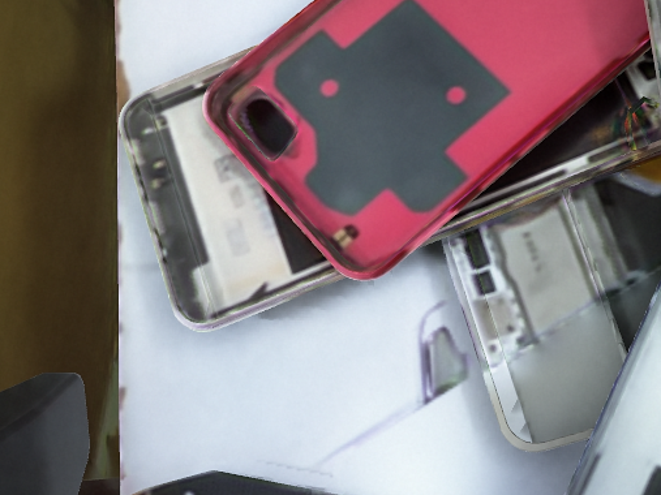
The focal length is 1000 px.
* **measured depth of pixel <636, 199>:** 26.9 cm
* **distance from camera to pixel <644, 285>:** 26.4 cm
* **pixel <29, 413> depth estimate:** 9.6 cm
